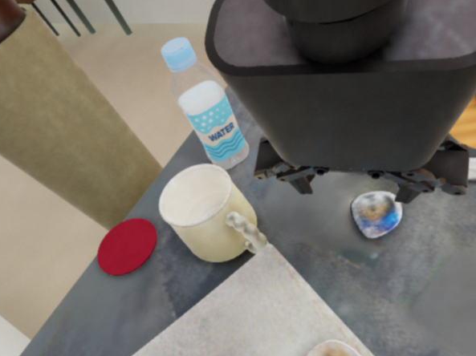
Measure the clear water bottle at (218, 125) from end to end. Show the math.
True size ≈ 13.7 cm
Endpoints: (185, 69), (239, 161)
Apparent size = √((239 − 185)² + (161 − 69)²) = 107 px
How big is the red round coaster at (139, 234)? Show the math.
True size ≈ 8.4 cm
Endpoints: (103, 270), (151, 223)
Apparent size = √((151 − 103)² + (270 − 223)²) = 67 px
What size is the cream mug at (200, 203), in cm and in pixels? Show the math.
True size ≈ 11.2 cm
Endpoints: (178, 173), (238, 255)
Apparent size = √((238 − 178)² + (255 − 173)²) = 102 px
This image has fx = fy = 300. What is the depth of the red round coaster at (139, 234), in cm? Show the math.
Depth = focal length × true size / apparent size = 300 × 8.4 / 67 = 37.6 cm
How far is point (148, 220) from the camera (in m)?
0.410
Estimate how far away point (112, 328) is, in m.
0.342
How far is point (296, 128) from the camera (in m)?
0.135
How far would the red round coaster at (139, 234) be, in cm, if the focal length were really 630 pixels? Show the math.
Depth = focal length × true size / apparent size = 630 × 8.4 / 67 = 79.0 cm
